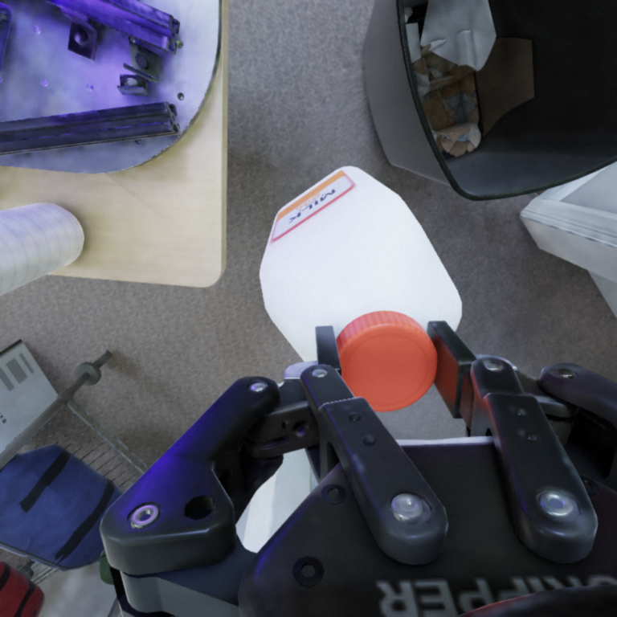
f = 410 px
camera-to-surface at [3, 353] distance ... 1.221 metres
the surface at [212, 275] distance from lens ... 0.438 metres
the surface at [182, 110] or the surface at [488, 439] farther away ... The surface at [182, 110]
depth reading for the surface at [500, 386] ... 0.112 metres
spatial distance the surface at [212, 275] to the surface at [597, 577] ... 0.409 metres
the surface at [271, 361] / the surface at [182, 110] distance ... 1.001 metres
